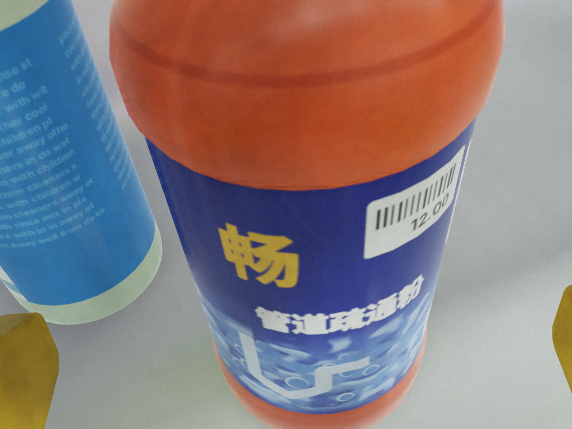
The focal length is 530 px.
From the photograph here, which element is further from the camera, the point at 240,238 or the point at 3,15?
the point at 3,15

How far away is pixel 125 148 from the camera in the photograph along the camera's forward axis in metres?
0.18

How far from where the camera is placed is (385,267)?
0.10 meters

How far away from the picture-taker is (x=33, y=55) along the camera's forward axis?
0.13m

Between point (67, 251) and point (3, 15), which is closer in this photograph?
point (3, 15)

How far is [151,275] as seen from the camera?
20.5 cm

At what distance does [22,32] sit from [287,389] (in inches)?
4.33

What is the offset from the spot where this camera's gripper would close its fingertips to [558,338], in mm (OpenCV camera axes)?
(47, 3, 0)

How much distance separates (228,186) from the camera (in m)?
0.09

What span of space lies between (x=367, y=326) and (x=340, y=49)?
67 millimetres

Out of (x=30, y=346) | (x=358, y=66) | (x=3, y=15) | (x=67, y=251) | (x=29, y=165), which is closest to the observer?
(x=358, y=66)

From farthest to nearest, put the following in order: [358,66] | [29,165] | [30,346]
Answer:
[29,165], [30,346], [358,66]

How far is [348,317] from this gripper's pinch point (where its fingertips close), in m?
0.02

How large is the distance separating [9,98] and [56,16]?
2.4 cm

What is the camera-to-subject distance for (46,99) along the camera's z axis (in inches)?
5.38

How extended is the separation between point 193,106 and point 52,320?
0.15 m

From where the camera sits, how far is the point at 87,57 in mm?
151

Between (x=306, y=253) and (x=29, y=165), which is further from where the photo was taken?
(x=29, y=165)

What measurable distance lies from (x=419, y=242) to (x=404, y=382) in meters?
0.07

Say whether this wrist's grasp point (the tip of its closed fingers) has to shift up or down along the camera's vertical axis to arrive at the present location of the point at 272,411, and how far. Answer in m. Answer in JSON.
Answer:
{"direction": "down", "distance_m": 0.038}

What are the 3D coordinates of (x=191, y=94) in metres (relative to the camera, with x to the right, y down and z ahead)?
(-0.013, -0.017, 0.075)

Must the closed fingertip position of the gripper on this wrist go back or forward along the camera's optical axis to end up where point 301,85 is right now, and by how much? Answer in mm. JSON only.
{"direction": "back", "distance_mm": 27}

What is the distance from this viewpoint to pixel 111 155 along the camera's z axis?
0.17 m

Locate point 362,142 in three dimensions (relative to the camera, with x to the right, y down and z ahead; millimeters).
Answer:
(11, -10, 75)

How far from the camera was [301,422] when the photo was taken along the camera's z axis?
0.495 feet

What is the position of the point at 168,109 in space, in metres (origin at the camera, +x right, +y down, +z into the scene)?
(-0.017, -0.016, 0.078)
